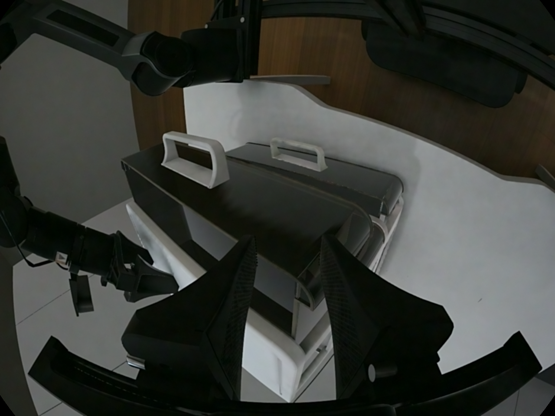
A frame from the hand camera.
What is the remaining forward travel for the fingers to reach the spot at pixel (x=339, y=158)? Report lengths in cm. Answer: Roughly 27.6 cm ahead of the tips.
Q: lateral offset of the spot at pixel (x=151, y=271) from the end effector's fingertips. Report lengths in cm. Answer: About 15.0 cm to the left, I think.
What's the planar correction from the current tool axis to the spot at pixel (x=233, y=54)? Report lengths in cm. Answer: To center the spot at pixel (x=233, y=54) on the tool axis, the gripper moves 7.7 cm to the left and 15.3 cm up.
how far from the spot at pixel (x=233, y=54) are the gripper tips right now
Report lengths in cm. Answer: I estimate 33.3 cm.
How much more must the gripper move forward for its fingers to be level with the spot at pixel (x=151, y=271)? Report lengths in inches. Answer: The spot at pixel (x=151, y=271) is 3.3 in ahead.
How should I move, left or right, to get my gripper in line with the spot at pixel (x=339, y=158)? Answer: Right, as far as I can tell.
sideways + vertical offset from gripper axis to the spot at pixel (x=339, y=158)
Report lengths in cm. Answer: Move 9.4 cm to the right and 1.8 cm down.
